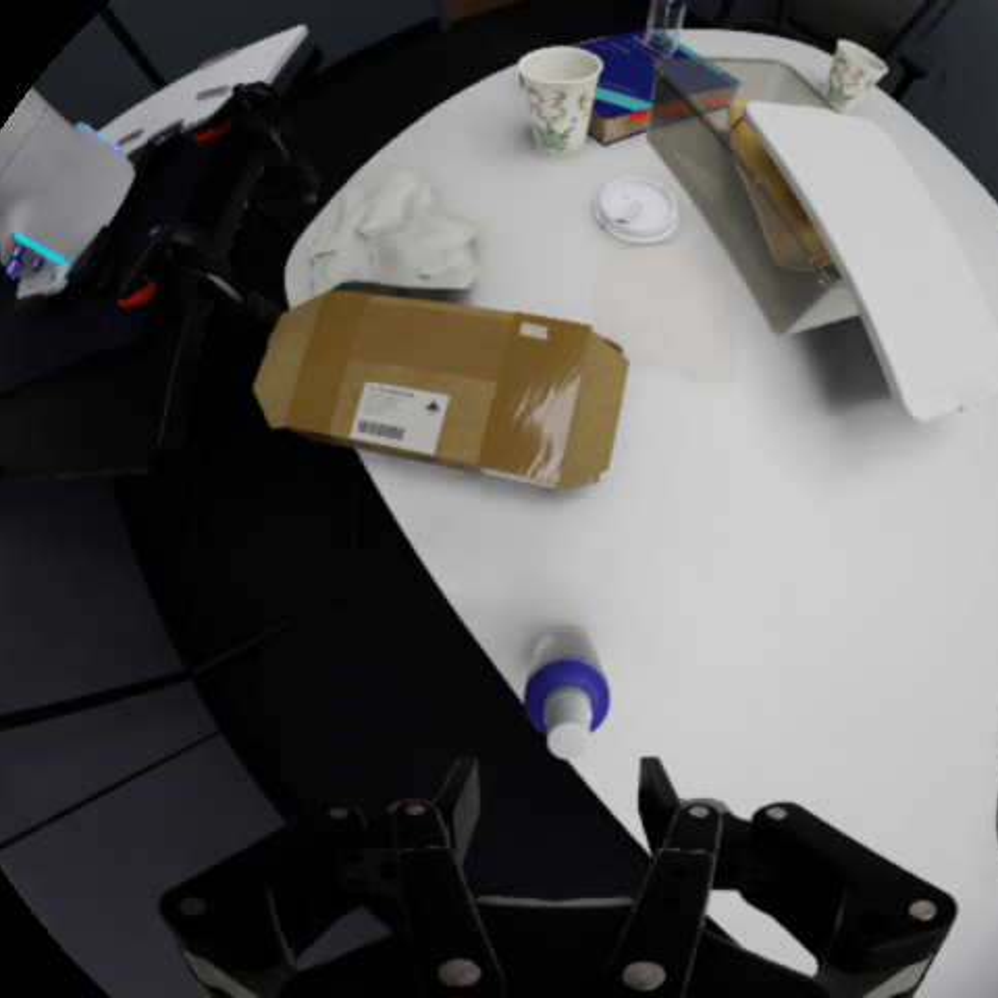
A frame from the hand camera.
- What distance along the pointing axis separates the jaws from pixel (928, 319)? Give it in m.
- 0.115 meters
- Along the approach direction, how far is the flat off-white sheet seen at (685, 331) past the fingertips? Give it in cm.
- 23.8 centimeters
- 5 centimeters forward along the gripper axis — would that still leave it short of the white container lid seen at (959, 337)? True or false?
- True
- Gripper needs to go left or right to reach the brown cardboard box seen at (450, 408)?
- Left
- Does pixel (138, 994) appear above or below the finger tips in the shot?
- Below
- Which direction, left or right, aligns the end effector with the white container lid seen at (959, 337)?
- Right
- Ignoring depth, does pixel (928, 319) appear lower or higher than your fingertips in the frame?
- Higher
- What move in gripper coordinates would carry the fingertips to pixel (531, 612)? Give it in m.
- 0.025 meters to the left, 0.029 meters up, 0.241 meters forward
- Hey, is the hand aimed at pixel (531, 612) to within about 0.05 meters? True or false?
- True
